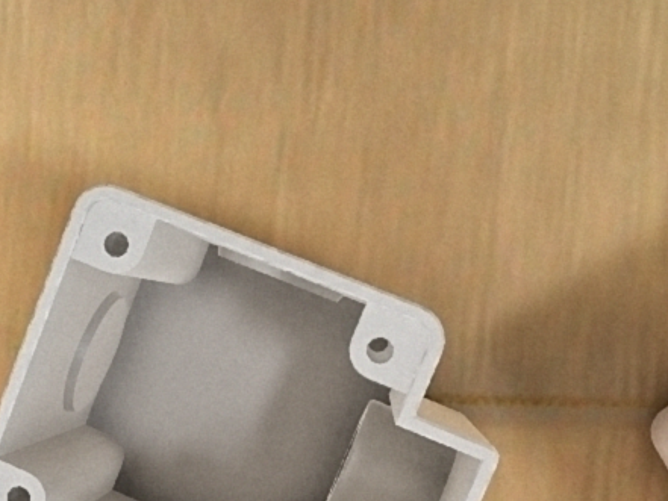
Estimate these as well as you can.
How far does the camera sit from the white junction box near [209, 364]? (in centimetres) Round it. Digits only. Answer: 20
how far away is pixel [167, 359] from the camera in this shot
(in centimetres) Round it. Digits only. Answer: 20
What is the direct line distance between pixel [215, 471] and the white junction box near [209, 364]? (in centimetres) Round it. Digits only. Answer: 2
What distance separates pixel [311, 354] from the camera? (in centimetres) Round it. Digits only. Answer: 20
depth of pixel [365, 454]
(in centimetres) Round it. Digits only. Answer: 17
